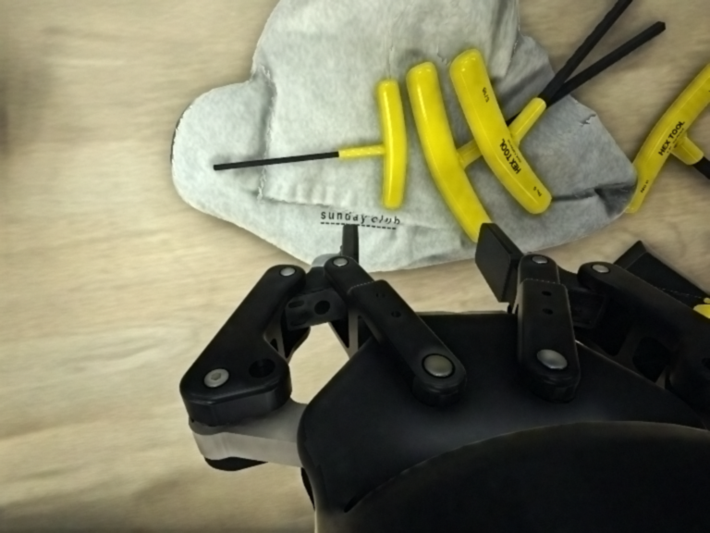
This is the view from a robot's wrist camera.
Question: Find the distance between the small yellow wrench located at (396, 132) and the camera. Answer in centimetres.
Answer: roughly 21.3 cm

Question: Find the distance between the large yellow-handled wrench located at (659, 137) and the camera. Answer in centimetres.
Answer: roughly 27.1 cm

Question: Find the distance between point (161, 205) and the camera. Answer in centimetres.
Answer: roughly 24.8 cm

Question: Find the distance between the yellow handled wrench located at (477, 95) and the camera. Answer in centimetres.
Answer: roughly 20.2 cm

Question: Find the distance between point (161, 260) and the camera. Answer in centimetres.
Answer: roughly 26.0 cm

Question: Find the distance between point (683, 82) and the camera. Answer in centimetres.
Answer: roughly 27.5 cm

